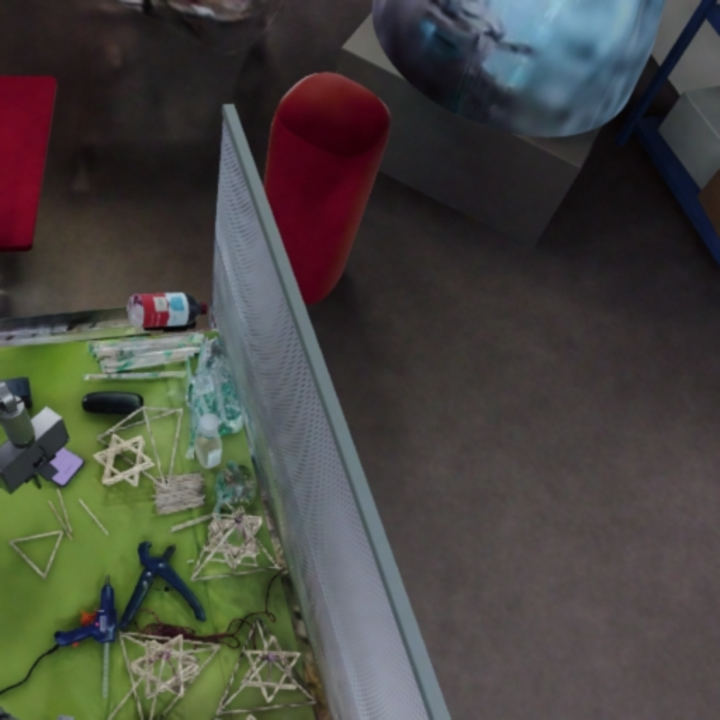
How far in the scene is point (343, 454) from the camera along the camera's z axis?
45.64 inches

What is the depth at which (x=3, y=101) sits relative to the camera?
2.718 meters

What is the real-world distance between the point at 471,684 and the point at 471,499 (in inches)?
23.13

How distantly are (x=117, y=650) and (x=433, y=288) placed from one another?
1963mm

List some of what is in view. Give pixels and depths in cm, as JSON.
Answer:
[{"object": "blue hot glue gun", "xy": [101, 627], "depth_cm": 154.4}, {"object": "empty wrappers", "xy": [215, 394], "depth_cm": 179.3}, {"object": "wrapped sticks", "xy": [108, 360], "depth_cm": 184.9}]

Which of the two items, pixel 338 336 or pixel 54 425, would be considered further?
pixel 338 336

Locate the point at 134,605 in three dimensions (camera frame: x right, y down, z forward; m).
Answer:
(-0.442, 0.480, 1.588)

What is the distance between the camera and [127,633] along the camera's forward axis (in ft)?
5.145

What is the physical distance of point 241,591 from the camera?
1.656 meters

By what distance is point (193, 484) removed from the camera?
1741 mm

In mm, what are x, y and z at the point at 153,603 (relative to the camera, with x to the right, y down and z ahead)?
(-409, 484, 1610)

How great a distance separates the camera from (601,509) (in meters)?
2.818

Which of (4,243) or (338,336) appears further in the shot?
(338,336)

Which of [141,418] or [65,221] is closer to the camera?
[141,418]

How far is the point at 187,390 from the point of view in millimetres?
1854

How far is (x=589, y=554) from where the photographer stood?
8.934 ft

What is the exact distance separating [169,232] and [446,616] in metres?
1.696

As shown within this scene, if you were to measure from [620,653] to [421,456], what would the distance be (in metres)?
0.885
